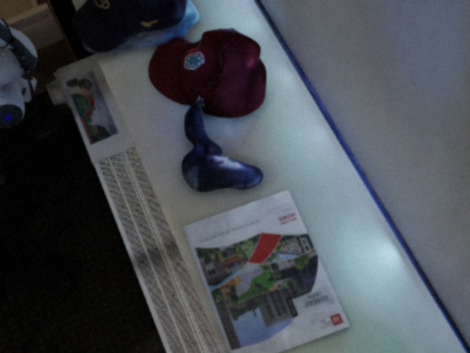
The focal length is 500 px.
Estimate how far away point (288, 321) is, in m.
0.917
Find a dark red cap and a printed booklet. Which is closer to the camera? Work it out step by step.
Dark red cap: pixel (208, 73), depth ≈ 106.3 cm
Printed booklet: pixel (282, 286), depth ≈ 94.0 cm
Compare the depths: 94.0 < 106.3
Closer to the camera: printed booklet
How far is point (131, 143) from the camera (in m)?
1.255
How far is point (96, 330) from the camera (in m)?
1.702
